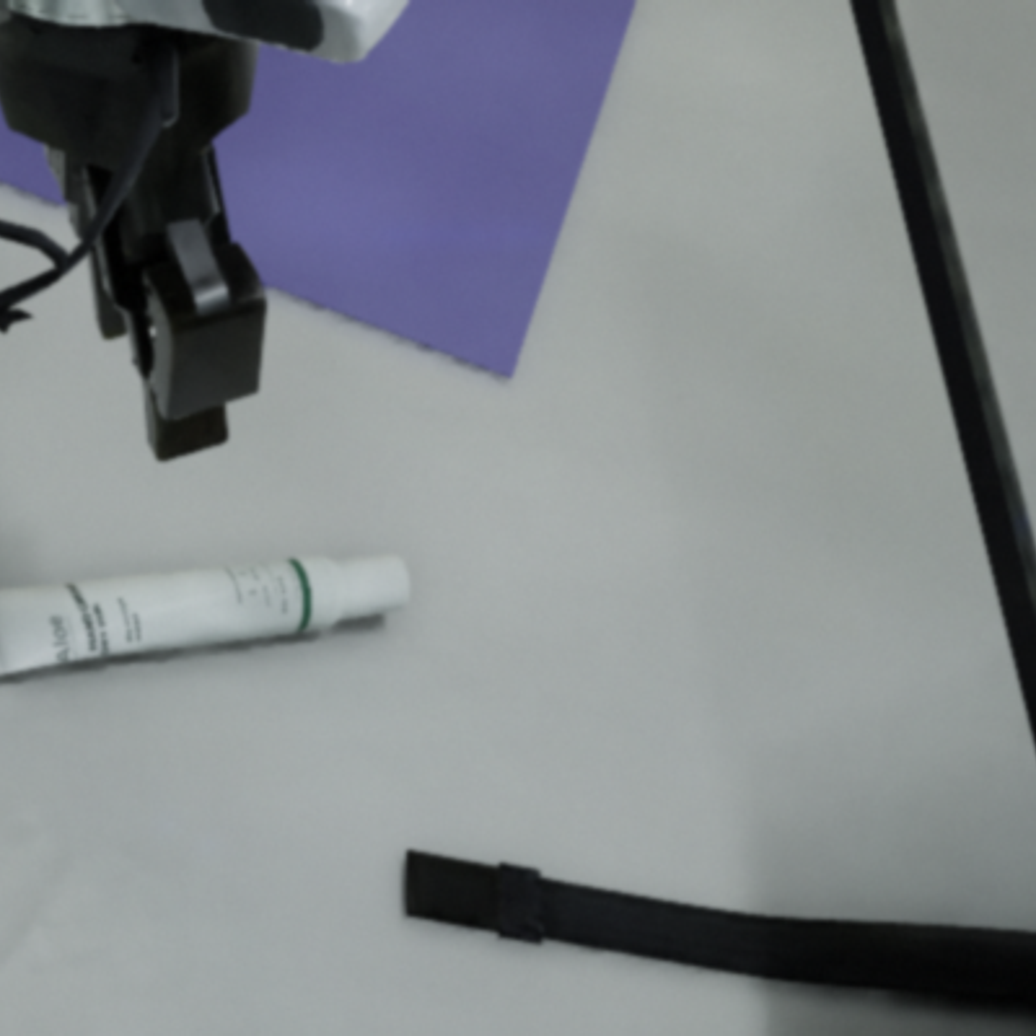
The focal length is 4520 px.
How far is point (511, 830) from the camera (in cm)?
134.4
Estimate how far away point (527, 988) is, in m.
1.30
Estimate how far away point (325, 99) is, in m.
1.57
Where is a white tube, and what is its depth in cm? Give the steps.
Pixel: (16, 625)
Edge pixels: (124, 578), (135, 652)
Size in the image = √((135 - 124)² + (652 - 578)²) = 75 px
Real size ≈ 2.3 cm
Distance = focal length × real size / size in the image = 4520 × 2.3 / 75 = 138.6 cm
